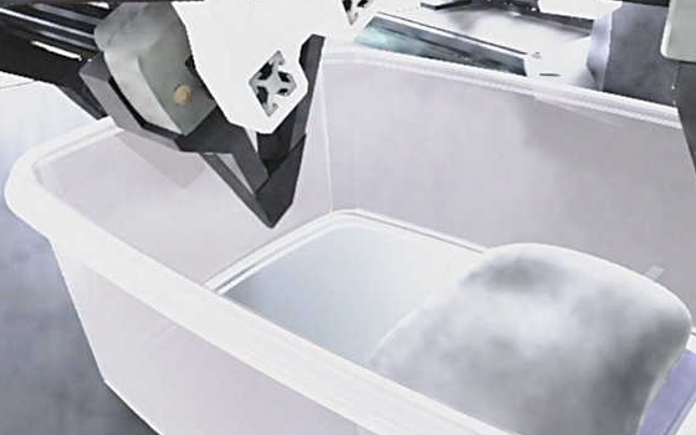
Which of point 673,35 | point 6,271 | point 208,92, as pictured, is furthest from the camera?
point 6,271

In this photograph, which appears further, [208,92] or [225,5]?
[208,92]

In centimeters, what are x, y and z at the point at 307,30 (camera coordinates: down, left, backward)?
(-3.8, 0.8, -13.2)

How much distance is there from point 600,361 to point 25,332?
192mm

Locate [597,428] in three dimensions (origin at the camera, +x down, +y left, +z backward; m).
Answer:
(0.041, -0.049, -0.122)

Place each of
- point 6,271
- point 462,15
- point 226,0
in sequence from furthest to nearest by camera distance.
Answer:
point 462,15
point 6,271
point 226,0

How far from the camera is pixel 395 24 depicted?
52.0 cm

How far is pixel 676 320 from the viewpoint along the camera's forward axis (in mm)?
158

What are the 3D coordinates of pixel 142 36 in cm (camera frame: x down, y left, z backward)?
(-3.6, 4.1, -13.2)

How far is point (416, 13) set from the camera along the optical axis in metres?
0.630

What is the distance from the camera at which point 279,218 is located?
0.218 m

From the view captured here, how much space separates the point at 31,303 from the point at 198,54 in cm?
16.1

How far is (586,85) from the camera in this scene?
14.68 inches

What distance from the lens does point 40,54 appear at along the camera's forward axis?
0.200 m

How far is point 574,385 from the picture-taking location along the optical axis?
126 millimetres

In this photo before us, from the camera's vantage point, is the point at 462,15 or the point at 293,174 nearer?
the point at 293,174

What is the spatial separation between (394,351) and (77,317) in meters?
0.141

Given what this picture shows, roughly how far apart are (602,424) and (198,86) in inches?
4.27

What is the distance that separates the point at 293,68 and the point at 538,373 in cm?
8.0

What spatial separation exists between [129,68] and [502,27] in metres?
0.502

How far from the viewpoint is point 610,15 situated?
0.351m

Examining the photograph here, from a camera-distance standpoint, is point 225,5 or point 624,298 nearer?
point 225,5

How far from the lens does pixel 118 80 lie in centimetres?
13.8
